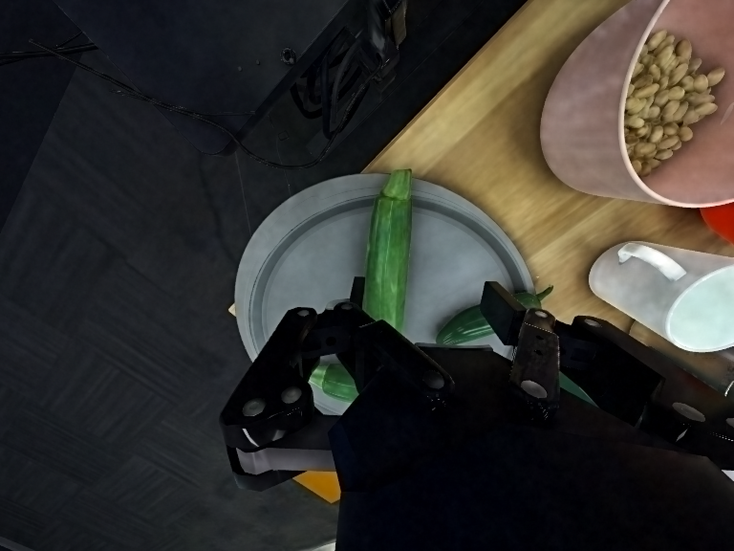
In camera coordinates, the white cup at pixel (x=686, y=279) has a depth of 17.3 cm.
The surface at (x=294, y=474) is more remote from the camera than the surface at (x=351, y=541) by 3.1 cm.
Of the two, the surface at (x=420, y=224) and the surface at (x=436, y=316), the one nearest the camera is the surface at (x=420, y=224).
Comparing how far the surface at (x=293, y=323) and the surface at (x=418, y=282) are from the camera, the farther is the surface at (x=418, y=282).
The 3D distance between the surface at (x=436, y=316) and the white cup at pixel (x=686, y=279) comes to 18.5 cm.
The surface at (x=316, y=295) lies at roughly 27.3 cm from the camera.
